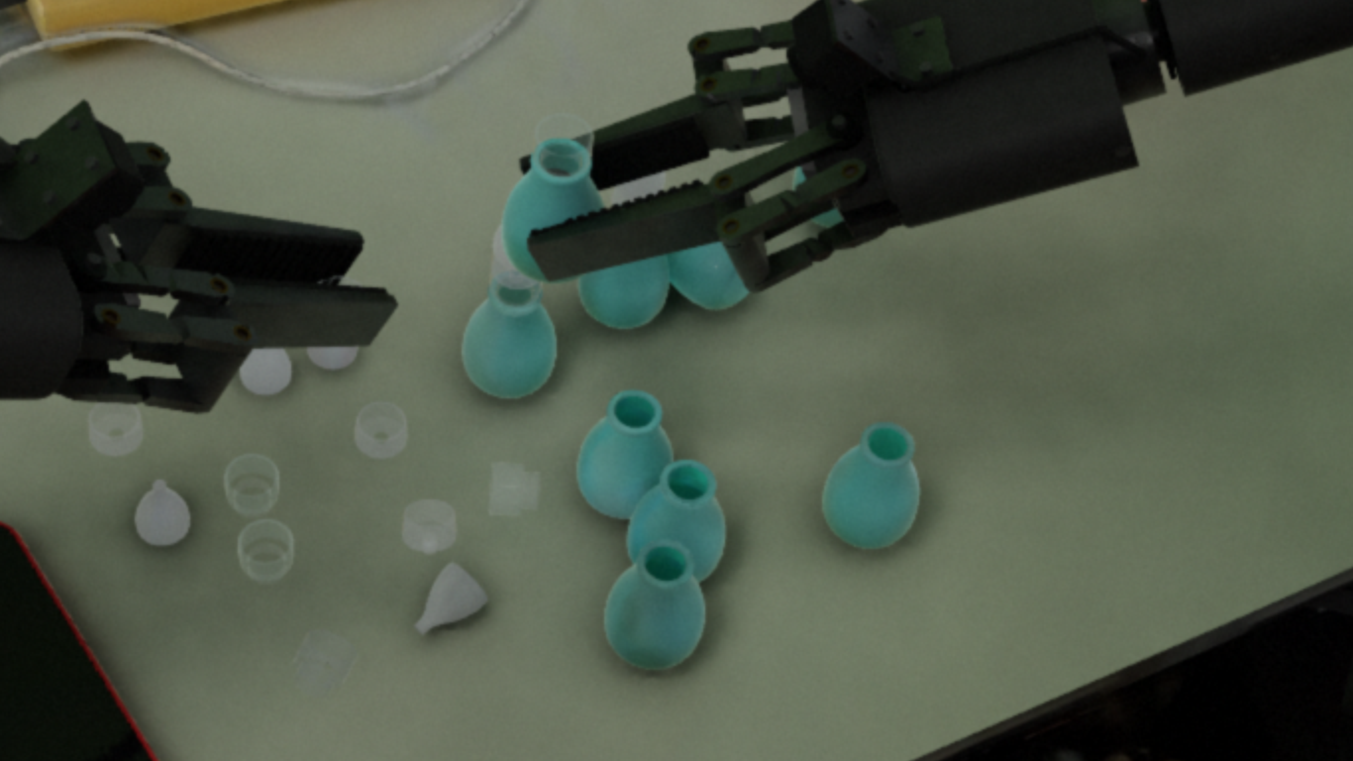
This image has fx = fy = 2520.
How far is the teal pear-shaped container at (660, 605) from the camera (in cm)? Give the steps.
Real span ≈ 3.6 cm
Opposite edges: (606, 604), (704, 604)
Span in pixels = 704 − 606 = 98 px
Distance = focal length × real span / span in pixels = 2520 × 3.6 / 98 = 92.6 cm
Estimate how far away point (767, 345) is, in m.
1.03
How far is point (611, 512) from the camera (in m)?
0.96
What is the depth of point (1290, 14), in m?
0.82
